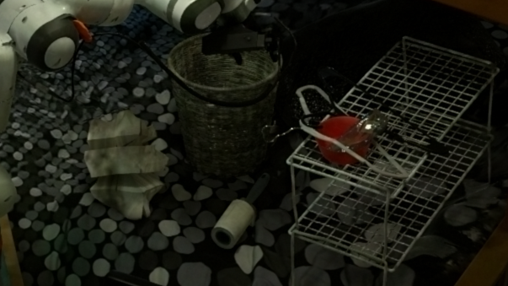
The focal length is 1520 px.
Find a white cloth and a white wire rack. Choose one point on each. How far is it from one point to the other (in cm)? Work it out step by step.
White cloth: at (125, 177), depth ≈ 356.9 cm
White wire rack: at (303, 216), depth ≈ 331.7 cm
Difference across the image ≈ 39.8 cm
Depth difference = 356.9 - 331.7 = 25.2 cm
Total distance = sqrt(difference across the image^2 + depth difference^2) = sqrt(39.8^2 + 25.2^2) = 47.1 cm
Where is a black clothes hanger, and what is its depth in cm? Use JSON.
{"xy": [432, 148], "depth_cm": 317.3}
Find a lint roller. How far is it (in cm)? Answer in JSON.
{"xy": [229, 222], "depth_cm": 342.7}
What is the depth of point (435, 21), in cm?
400.3
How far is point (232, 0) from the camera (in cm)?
324.2
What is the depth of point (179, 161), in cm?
372.8
